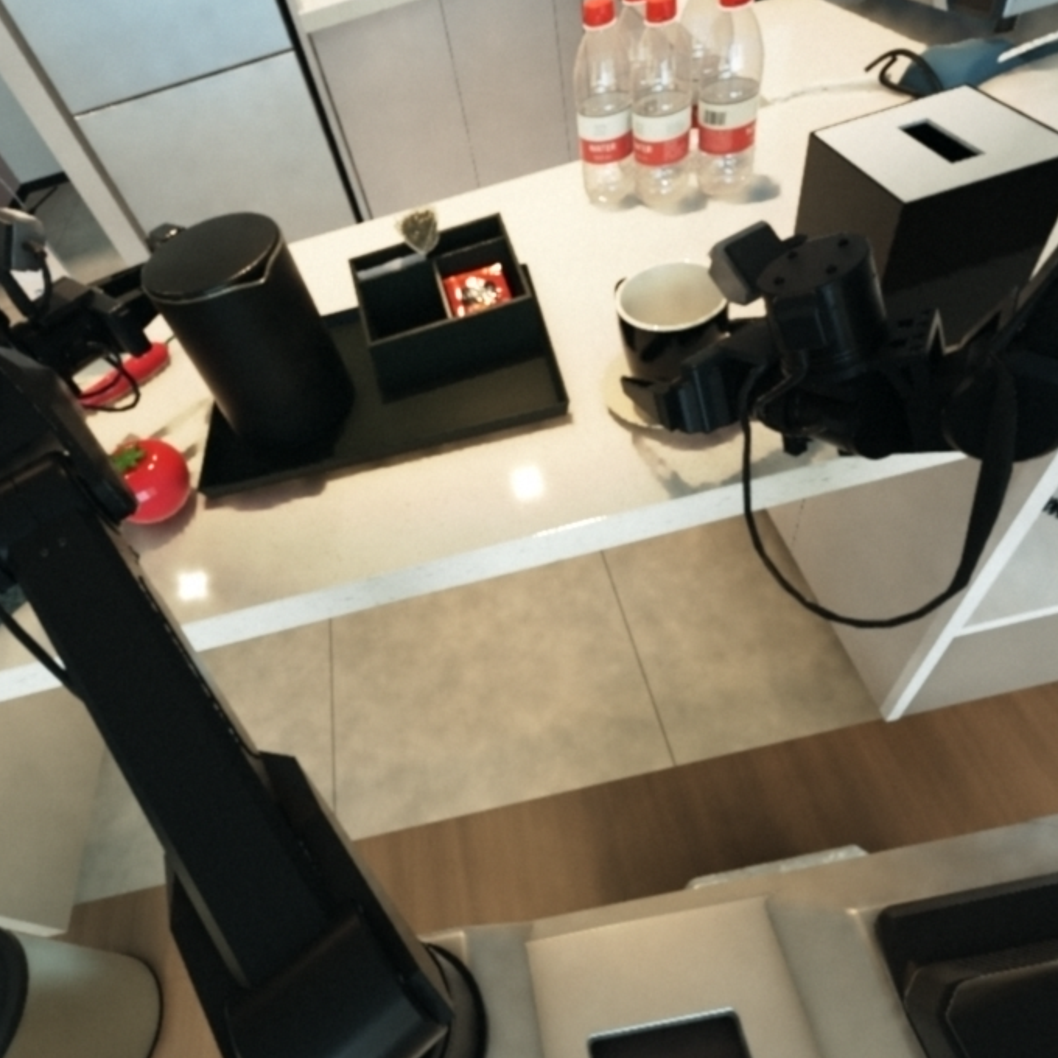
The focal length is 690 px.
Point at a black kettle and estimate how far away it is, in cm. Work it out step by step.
Location: (252, 363)
Edges: (195, 224), (301, 448)
Apparent size = √((301 - 195)² + (448 - 224)²) = 248 px
Actual size ≈ 21.2 cm
Depth = focal length · actual size / apparent size = 690 · 21.2 / 248 = 59.0 cm
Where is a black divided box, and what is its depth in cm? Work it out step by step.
Location: (416, 353)
Edges: (362, 326), (524, 276)
Apparent size = √((524 - 362)² + (326 - 276)²) = 170 px
Actual size ≈ 16.4 cm
Depth = focal length · actual size / apparent size = 690 · 16.4 / 170 = 66.6 cm
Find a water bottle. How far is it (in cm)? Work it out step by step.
Location: (738, 84)
Edges: (698, 93), (758, 99)
Apparent size = √((758 - 698)² + (99 - 93)²) = 60 px
Actual size ≈ 6.1 cm
Depth = focal length · actual size / apparent size = 690 · 6.1 / 60 = 70.2 cm
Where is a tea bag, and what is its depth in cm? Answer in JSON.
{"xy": [423, 240], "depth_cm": 66.1}
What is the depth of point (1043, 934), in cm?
34.6
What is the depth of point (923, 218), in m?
0.486
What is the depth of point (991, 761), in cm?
108.4
